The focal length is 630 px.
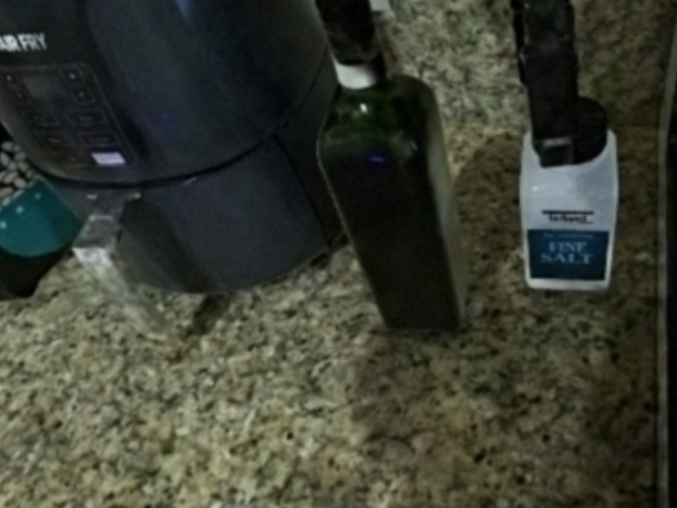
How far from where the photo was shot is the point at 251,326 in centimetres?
61.6

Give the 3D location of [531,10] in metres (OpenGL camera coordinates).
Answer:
(0.107, 0.135, -0.335)

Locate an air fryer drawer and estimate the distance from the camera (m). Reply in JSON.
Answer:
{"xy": [194, 226], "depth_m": 0.556}

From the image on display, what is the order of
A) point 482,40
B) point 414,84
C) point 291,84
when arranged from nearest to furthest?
point 414,84, point 291,84, point 482,40

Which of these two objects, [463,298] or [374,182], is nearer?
[374,182]

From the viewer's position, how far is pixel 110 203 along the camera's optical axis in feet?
1.709

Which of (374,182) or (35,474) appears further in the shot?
(35,474)

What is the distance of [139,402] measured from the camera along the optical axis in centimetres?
59.8

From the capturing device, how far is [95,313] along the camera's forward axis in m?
0.680

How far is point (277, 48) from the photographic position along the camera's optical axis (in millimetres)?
499

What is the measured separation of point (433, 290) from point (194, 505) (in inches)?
9.88

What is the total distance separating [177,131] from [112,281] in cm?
13.3

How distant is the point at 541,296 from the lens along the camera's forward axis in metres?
0.549

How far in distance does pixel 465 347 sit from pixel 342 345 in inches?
4.36

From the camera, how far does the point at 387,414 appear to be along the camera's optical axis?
0.523 metres

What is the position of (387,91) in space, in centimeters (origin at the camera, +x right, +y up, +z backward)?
(3.1, 10.0, -38.7)

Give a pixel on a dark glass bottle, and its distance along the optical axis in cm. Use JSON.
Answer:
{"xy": [395, 205], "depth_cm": 42.7}

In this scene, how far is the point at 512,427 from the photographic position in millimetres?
486

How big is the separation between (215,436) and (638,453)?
33.8 cm
